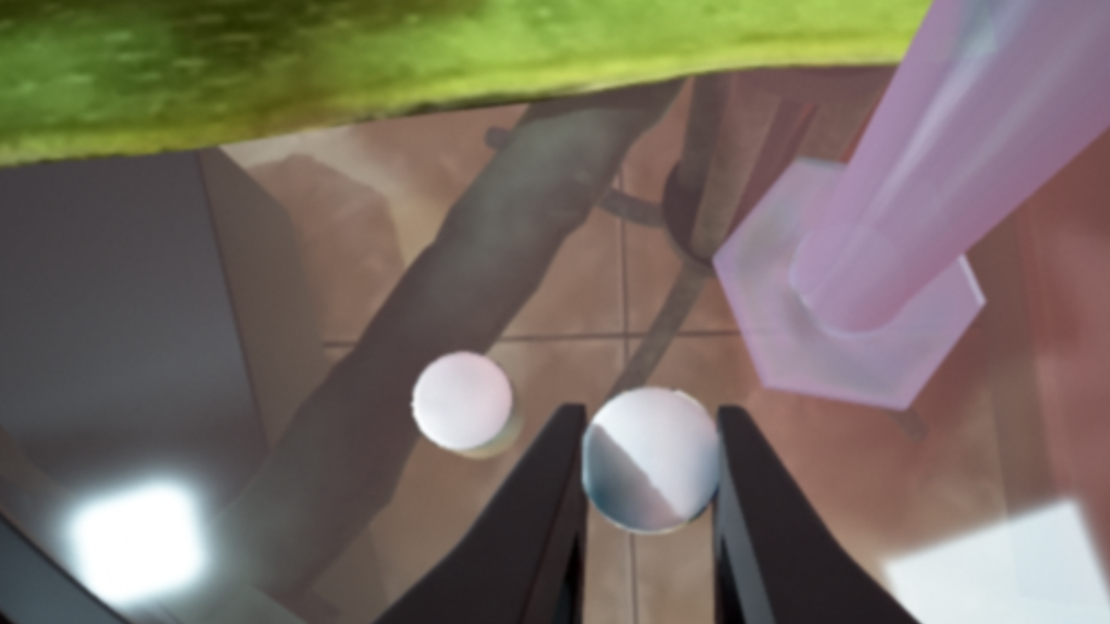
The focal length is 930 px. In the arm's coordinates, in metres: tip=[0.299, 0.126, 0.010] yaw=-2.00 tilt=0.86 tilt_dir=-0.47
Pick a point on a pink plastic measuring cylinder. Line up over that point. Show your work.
Pink plastic measuring cylinder: at (840, 286)
Spot straight below the gripper: (637, 467)
Offset right in the image: about 0.032 m
Offset up in the image: about 0.028 m
Image right, in the arm's axes = (cos(yaw), sin(yaw)) = (cos(-2.00), sin(-2.00)) = (-0.416, -0.909)
Image up, in the arm's axes = (-sin(yaw), cos(yaw)) = (0.909, -0.416)
Move = offset right * image right + offset up * image up = 0.032 * (-0.416, -0.909) + 0.028 * (0.909, -0.416) = (0.012, -0.041) m
New position = tip + move = (0.299, 0.126) + (0.012, -0.041) = (0.311, 0.085) m
Length of the move = sqrt(0.012^2 + (-0.041)^2) = 0.043 m
Lined up to begin with (within 0.02 m)? 0.043 >= 0.02, so no
